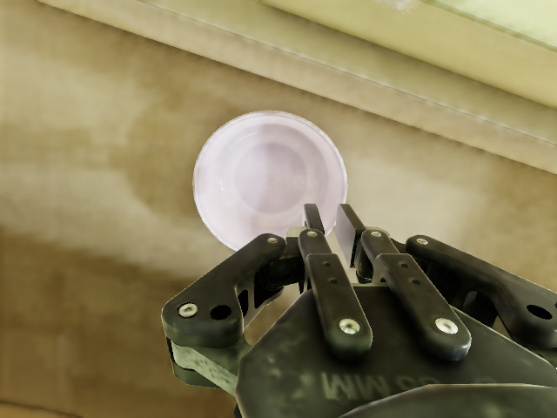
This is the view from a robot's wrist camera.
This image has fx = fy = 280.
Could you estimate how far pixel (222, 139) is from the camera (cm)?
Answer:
21.0 centimeters
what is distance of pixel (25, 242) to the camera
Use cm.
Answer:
27.3 centimeters
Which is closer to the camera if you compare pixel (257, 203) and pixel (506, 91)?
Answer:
Pixel (506, 91)
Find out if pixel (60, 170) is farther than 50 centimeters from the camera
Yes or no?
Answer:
No
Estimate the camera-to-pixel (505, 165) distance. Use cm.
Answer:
24.3 centimeters
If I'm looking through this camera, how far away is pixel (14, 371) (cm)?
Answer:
33.7 centimeters
